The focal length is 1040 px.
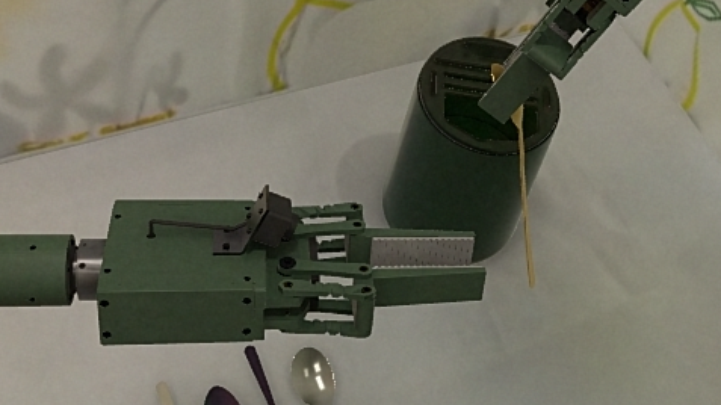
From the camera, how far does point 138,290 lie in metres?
0.603

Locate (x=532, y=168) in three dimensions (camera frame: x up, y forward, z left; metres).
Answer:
(0.034, 1.034, -0.174)

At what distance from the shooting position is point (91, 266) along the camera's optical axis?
63.0 centimetres

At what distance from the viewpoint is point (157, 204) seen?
2.209ft

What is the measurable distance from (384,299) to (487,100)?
16.3cm

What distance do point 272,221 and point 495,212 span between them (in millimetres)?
482

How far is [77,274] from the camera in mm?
629

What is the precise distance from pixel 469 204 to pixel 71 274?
0.505m

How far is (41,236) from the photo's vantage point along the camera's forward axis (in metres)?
0.637

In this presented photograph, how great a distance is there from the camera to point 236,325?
62.3 centimetres

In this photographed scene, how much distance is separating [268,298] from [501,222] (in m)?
0.519

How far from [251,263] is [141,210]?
0.087 meters

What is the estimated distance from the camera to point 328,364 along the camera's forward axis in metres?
1.054

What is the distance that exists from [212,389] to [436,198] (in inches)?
11.22

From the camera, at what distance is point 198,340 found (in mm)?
627

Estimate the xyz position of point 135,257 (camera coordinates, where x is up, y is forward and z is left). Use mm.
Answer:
(-32, 627, 131)

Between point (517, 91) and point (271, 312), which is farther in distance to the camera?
point (517, 91)

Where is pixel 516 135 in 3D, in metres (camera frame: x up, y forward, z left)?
(0.075, 1.142, -0.174)

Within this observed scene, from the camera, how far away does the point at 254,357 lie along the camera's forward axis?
1058 millimetres
